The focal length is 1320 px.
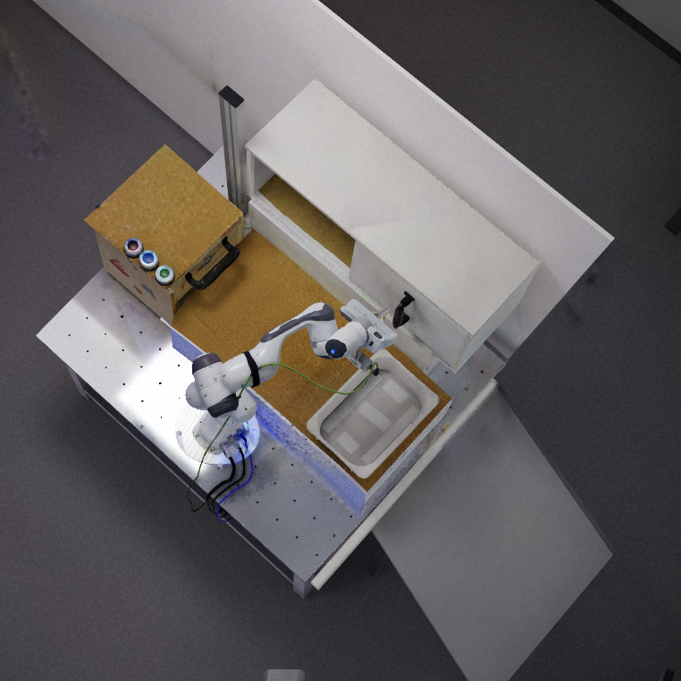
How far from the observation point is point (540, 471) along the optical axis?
496.5cm

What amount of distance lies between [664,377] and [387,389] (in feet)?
5.622

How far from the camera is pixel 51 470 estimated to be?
570.7 centimetres

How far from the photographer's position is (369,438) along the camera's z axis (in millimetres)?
4766

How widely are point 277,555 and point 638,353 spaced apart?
2.098 meters

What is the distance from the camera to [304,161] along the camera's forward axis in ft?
14.521

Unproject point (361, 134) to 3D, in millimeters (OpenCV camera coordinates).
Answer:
(71, -696, 4472)

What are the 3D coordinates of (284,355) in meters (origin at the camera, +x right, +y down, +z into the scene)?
(-0.205, 0.054, 4.860)

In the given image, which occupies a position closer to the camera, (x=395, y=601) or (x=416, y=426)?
(x=416, y=426)

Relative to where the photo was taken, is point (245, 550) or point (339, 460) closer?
point (339, 460)

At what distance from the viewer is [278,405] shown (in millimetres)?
4796

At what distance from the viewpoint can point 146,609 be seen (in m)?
5.527

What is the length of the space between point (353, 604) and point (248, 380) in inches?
67.29

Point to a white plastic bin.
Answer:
(397, 405)

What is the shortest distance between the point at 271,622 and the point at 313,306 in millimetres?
1789

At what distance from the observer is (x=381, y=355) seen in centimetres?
476.9

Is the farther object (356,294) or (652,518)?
(652,518)

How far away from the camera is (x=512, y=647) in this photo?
474.5 centimetres
